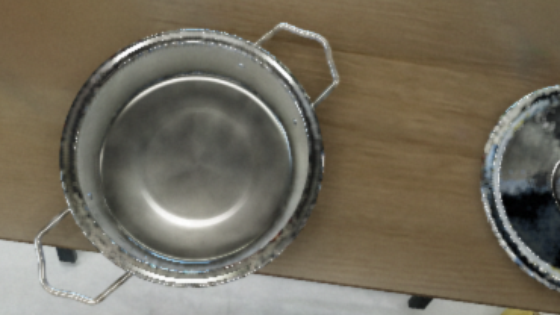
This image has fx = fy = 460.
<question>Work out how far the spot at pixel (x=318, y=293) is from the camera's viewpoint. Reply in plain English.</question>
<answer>The depth is 888 mm.</answer>
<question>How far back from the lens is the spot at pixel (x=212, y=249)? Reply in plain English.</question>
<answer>Depth: 196 mm.</answer>
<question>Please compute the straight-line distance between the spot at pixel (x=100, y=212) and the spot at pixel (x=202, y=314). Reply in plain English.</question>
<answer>Best guess: 724 mm.</answer>
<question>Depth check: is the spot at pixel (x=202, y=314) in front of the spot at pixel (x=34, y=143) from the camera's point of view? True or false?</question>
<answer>False.</answer>
